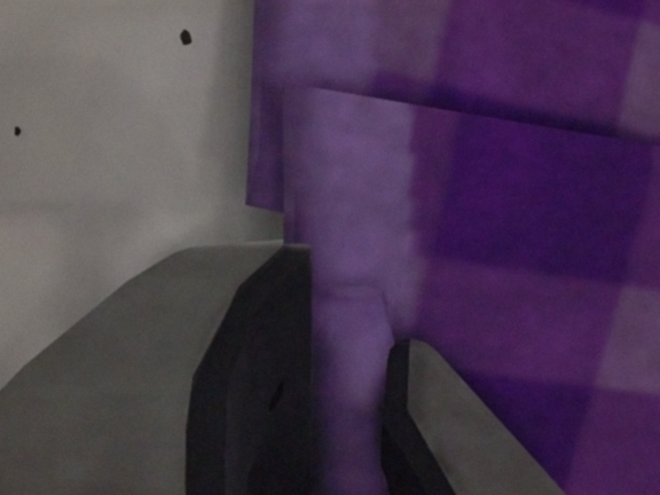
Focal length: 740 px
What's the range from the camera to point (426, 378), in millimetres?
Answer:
I'd say 79 millimetres.
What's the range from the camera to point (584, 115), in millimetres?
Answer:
I'd say 94 millimetres.
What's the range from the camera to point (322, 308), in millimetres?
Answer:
I'd say 87 millimetres.
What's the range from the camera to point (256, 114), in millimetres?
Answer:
I'd say 90 millimetres.
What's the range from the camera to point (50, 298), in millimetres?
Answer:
I'd say 104 millimetres.
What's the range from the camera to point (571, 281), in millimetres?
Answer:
I'd say 93 millimetres.
